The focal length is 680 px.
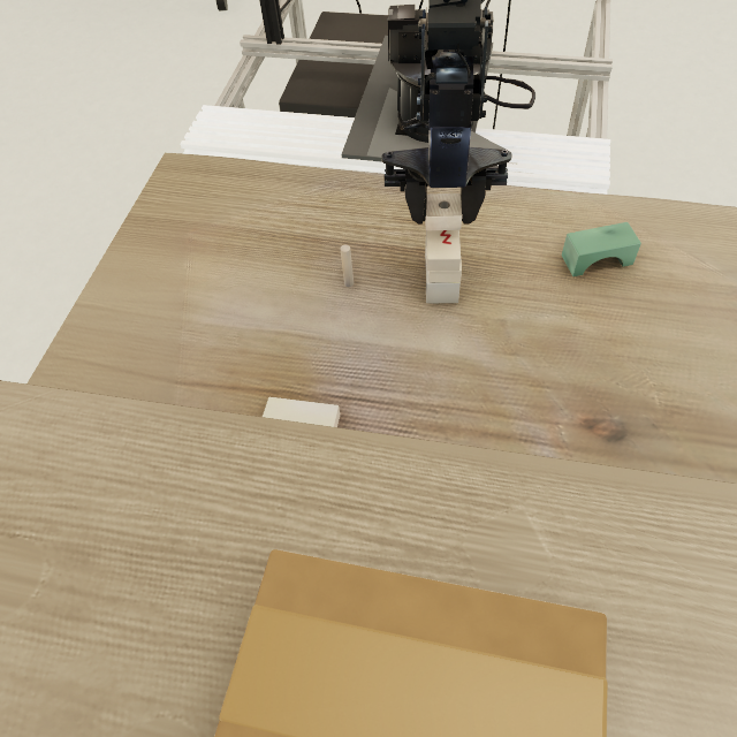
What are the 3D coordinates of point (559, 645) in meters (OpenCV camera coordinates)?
(0.078, 0.113, 0.279)

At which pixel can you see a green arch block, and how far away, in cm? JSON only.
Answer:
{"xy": [598, 241], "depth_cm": 63.6}

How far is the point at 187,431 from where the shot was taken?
423mm

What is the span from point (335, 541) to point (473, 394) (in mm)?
243

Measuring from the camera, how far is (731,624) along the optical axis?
13.44 inches

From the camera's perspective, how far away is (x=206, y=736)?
0.33 meters

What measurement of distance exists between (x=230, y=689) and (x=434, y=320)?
0.41 meters

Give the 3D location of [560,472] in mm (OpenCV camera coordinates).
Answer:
(110, 60, 394)

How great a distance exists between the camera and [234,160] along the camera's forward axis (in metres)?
0.78

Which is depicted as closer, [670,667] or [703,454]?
[670,667]

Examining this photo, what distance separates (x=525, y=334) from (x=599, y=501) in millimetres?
256

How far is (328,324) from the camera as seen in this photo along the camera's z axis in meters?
0.64

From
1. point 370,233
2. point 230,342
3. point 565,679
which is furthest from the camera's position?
point 370,233

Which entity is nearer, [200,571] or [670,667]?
[670,667]

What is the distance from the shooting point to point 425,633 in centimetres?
28.5

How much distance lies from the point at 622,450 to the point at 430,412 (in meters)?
0.16

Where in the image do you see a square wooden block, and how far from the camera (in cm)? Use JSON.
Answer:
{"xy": [446, 210], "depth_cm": 58.6}

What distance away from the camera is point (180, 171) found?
776 millimetres

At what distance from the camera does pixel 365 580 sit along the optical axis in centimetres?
29.9
